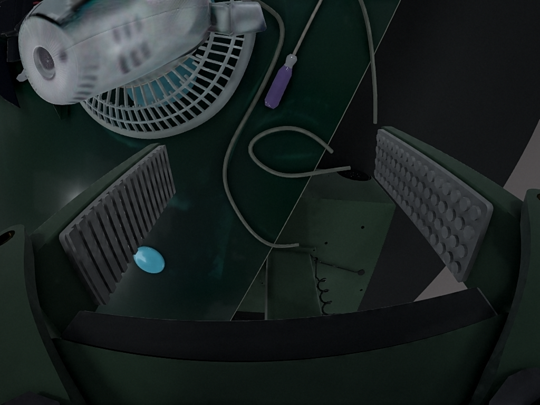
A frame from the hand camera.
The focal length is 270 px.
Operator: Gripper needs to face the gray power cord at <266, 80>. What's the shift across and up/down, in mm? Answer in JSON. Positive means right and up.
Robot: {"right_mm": -4, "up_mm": 25}
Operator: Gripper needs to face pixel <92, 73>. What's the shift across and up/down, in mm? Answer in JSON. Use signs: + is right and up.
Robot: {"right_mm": -104, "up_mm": 45}
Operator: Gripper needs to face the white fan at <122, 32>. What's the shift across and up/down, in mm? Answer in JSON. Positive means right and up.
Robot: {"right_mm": -82, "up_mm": 65}
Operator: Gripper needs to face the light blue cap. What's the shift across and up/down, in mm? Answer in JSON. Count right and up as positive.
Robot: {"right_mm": -173, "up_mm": -227}
